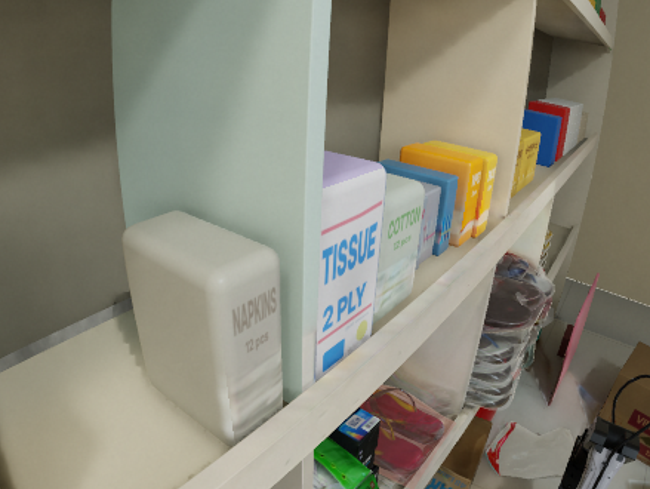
Q1. Checking: how far is the white plastic bag at <524, 458> from my camera right now in centimeters? Just the number.
A1. 136.2

Q2. What distance is there between the white plastic bag at <524, 458> and point <452, 440> in centimeters? Just the number.
A2. 73.5

Q3. Which has more distance from the camera: point <258, 286> or point <470, 378>?
A3. point <470, 378>

Q4. Can you tell how far point <147, 3> is from the camera in centimeters? Just the number.
A4. 33.7

Q5. Depth order question: does point <533, 248> come after point <452, 440> going away from the camera?
A5. yes

